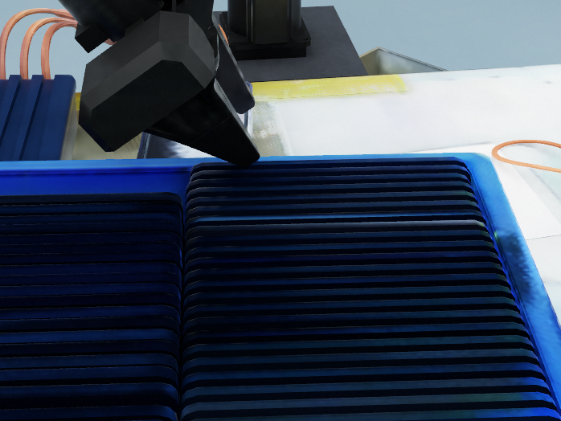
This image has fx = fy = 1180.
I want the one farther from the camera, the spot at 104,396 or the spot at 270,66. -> The spot at 270,66 is deeper.
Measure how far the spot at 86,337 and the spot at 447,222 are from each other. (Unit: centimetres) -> I get 18.6 centimetres.
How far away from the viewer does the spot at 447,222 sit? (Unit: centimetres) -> I'd say 56.6 centimetres.
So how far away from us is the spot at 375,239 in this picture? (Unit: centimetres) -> Around 55.5 centimetres.
